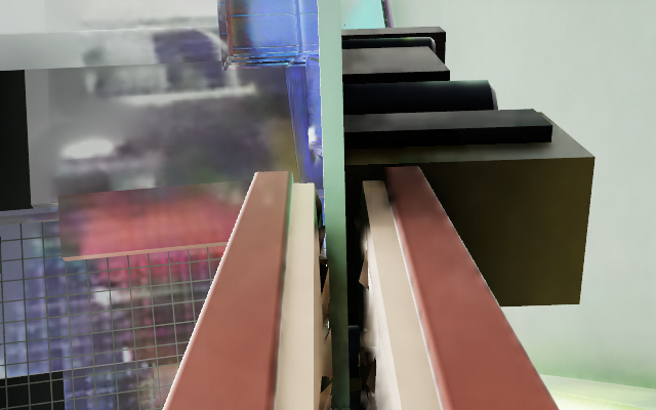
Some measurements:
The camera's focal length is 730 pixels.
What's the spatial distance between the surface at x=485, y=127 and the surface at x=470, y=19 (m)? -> I get 0.435 m.
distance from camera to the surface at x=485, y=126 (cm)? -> Somewhere near 8.4 cm.
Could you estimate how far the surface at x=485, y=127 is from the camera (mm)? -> I'd say 84 mm.
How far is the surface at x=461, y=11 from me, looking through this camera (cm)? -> Close to 50.9 cm.
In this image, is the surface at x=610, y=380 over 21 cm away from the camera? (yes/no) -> Yes.
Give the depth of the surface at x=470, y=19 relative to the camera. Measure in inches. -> 19.5 in, roughly.
